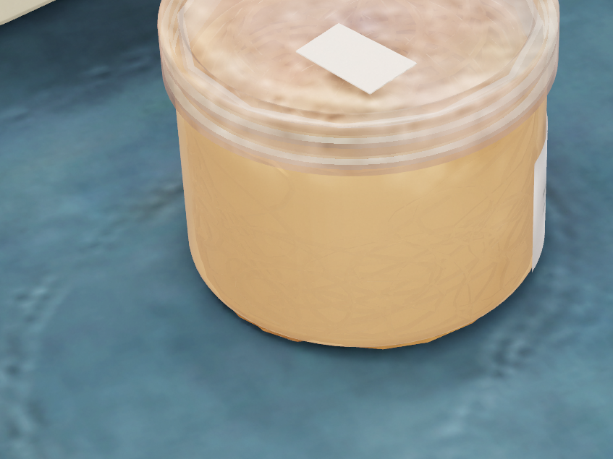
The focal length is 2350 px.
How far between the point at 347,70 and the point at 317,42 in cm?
1.2

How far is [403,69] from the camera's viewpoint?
18.77 inches

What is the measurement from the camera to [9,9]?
0.601 meters

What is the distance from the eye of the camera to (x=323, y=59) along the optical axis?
1.577 ft

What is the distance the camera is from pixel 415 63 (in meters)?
0.478

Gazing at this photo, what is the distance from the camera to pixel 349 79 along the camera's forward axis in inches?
18.70

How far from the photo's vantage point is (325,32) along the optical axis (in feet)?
1.601

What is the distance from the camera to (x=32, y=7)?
60.6cm

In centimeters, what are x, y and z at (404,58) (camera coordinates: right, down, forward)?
(2.0, -3.5, 48.0)

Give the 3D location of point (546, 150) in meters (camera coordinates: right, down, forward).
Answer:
(0.052, -0.017, 0.508)

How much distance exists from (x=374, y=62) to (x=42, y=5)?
158 millimetres

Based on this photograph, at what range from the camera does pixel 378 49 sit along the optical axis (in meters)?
0.483

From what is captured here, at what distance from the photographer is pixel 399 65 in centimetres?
47.8

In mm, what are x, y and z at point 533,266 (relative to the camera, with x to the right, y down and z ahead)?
(50, 8, 517)
